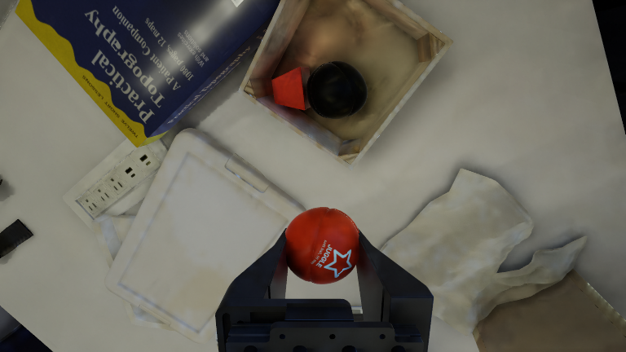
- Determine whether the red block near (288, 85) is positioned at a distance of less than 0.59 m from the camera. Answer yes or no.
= yes
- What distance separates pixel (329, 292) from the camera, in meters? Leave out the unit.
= 0.399
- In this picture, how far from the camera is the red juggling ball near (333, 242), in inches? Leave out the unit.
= 6.6
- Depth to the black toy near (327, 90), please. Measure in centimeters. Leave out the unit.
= 23.8
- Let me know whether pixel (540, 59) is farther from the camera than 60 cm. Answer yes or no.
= no
